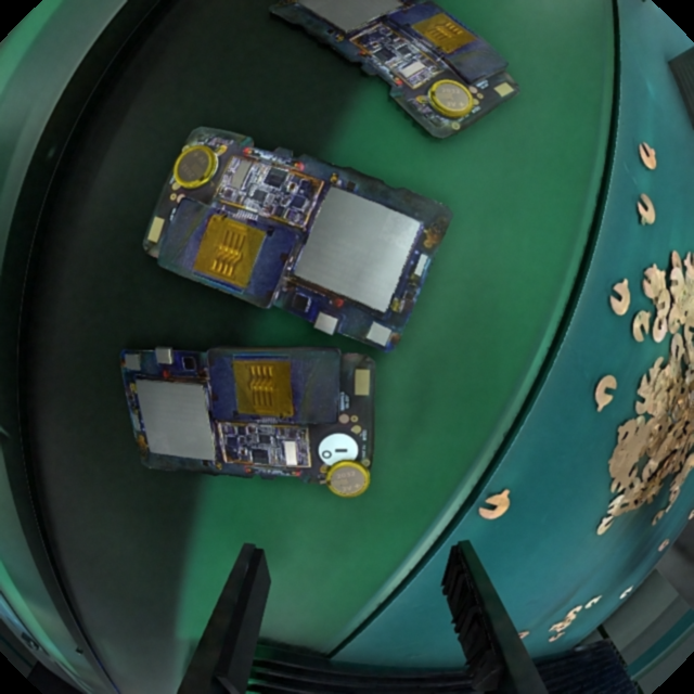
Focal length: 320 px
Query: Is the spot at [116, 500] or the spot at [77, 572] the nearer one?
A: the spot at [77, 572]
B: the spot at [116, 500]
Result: B
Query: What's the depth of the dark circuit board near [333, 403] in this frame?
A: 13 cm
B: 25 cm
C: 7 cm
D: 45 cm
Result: A
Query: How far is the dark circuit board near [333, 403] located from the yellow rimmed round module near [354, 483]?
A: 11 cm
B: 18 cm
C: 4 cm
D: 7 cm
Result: C
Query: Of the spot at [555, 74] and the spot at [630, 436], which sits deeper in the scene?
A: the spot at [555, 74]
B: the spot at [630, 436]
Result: B
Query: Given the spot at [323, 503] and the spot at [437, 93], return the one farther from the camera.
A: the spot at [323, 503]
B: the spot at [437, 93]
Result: A
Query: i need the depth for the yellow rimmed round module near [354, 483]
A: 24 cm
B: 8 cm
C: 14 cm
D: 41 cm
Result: C
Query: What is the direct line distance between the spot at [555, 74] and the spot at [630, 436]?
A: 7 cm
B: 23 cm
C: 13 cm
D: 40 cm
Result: B
